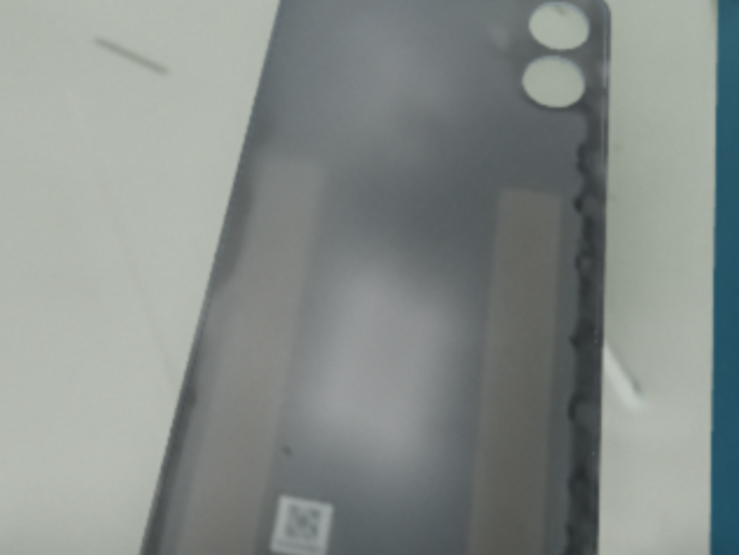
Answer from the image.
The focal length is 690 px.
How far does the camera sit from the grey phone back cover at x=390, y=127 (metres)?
0.150
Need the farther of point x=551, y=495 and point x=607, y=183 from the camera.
point x=607, y=183
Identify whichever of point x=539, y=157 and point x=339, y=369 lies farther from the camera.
point x=539, y=157
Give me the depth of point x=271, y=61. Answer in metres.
0.156
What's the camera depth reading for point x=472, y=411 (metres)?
0.125
